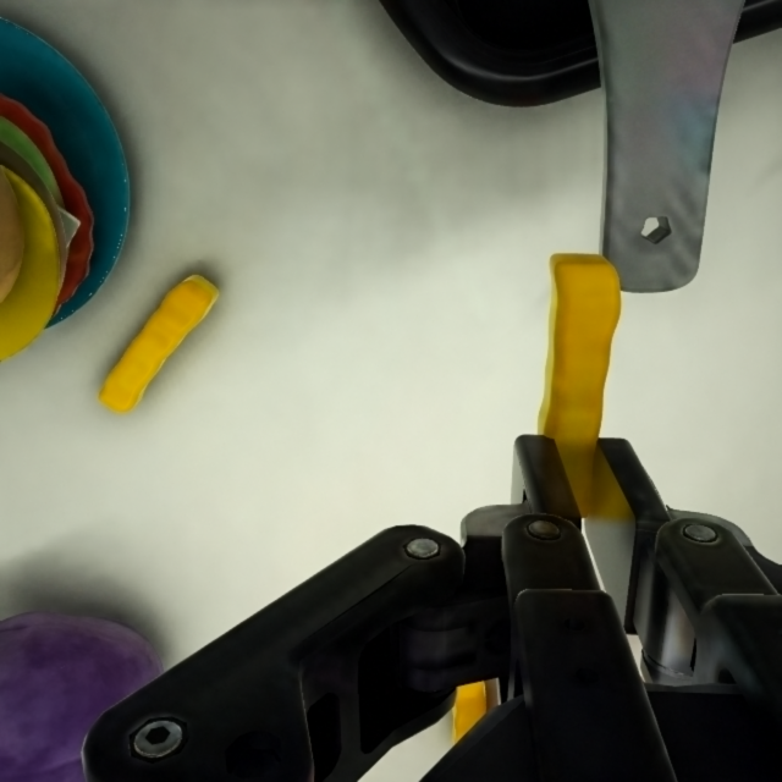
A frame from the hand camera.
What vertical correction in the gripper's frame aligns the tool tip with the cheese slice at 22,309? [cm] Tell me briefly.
Go 1.7 centimetres up.
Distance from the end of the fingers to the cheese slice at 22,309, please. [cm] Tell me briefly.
approx 15.7 centimetres
